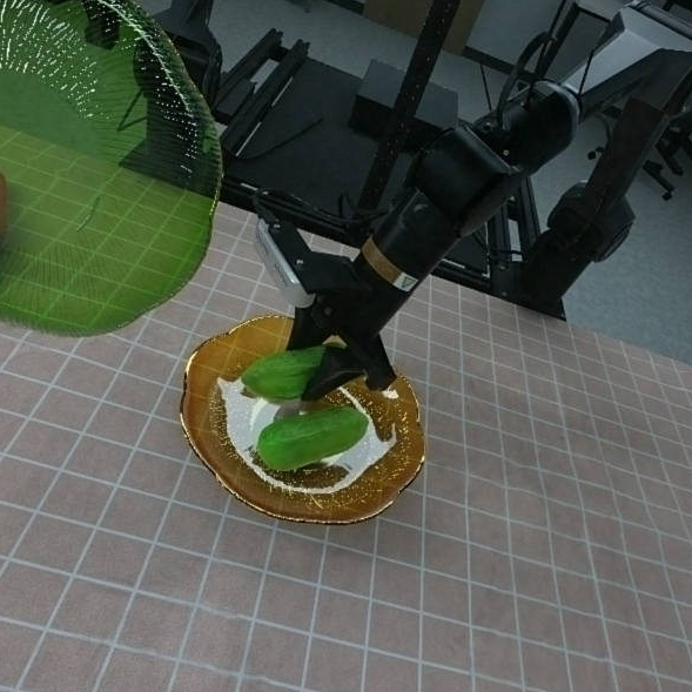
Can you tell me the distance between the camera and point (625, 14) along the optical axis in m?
0.462

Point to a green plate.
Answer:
(67, 194)

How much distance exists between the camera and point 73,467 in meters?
0.424

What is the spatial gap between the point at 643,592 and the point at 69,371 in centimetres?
62.0

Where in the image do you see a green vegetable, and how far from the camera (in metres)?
(343,434), 0.486 metres

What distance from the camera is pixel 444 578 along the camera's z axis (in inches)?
18.11

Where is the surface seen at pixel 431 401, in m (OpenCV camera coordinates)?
(0.103, 0.068, 0.610)

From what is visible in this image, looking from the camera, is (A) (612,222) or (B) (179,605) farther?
(A) (612,222)

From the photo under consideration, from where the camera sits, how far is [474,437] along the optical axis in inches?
23.31

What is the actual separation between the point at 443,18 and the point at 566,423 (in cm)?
52.1

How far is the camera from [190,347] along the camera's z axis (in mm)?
552

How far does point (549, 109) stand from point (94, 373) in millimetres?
454

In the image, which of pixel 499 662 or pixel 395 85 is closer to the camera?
pixel 499 662

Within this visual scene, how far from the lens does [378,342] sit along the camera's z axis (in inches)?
18.29

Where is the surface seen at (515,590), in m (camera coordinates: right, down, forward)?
(0.162, 0.234, 0.474)

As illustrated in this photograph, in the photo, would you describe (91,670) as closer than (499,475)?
Yes

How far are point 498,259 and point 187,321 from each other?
0.515 m

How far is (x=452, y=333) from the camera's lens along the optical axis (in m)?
0.715

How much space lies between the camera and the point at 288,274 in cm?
39.1
